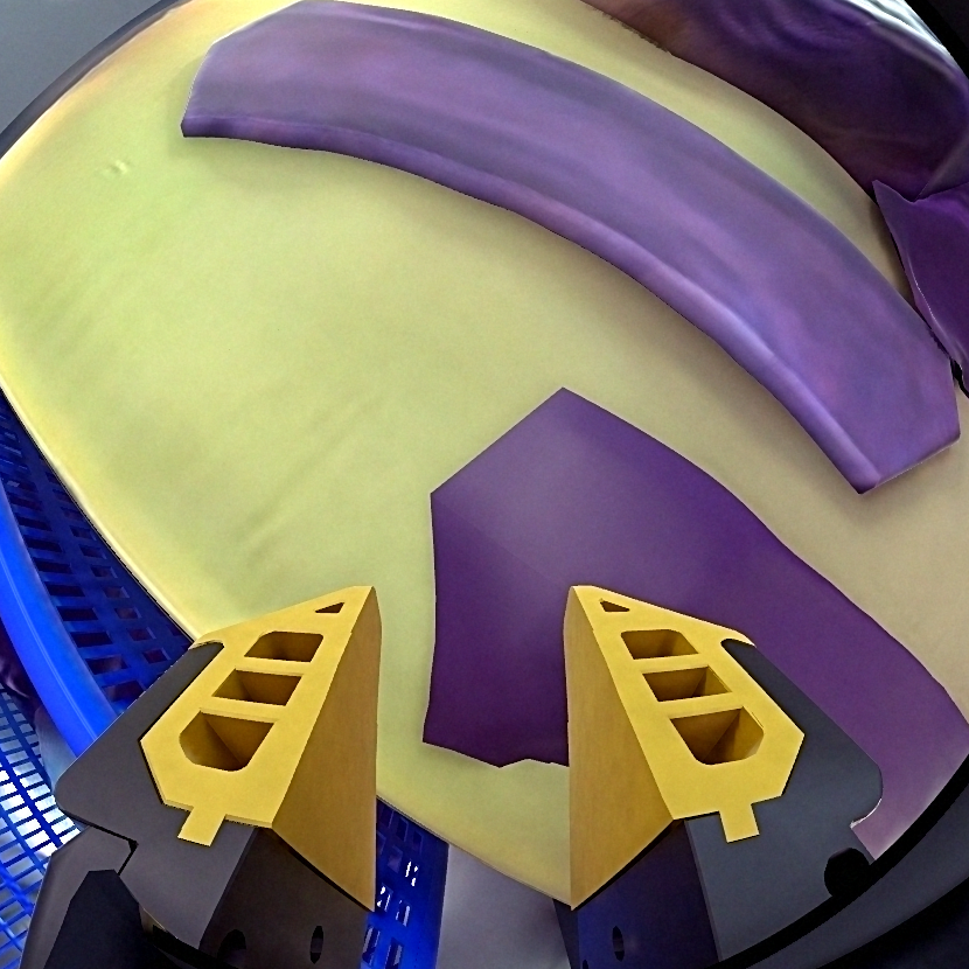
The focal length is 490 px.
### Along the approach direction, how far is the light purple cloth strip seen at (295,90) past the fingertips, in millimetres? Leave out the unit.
189

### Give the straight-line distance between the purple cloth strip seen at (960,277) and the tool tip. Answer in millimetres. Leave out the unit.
318

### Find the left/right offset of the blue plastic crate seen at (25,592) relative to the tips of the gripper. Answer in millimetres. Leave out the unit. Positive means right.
-202

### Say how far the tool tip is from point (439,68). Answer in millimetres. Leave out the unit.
246

